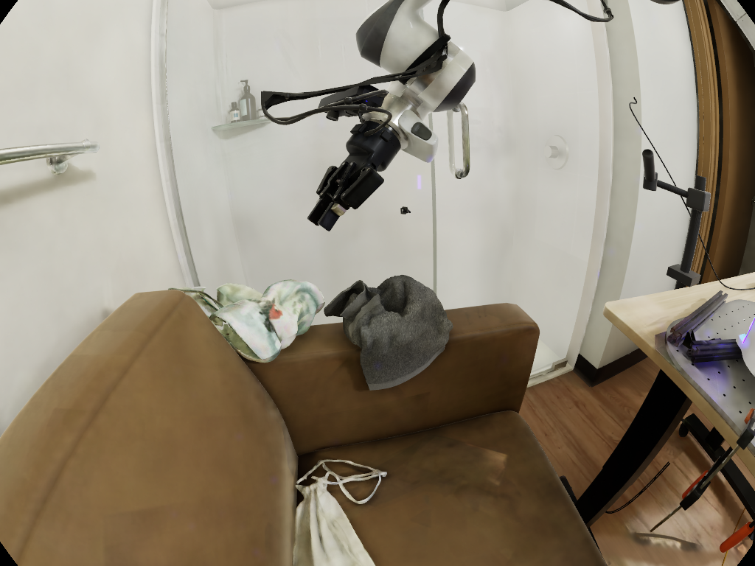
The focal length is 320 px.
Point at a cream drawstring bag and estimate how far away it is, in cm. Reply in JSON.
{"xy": [320, 512], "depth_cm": 42.5}
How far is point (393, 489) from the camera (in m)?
0.492
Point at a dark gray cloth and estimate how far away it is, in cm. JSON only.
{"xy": [415, 337], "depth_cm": 48.2}
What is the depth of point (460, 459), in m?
0.530
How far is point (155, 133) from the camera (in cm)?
62.1
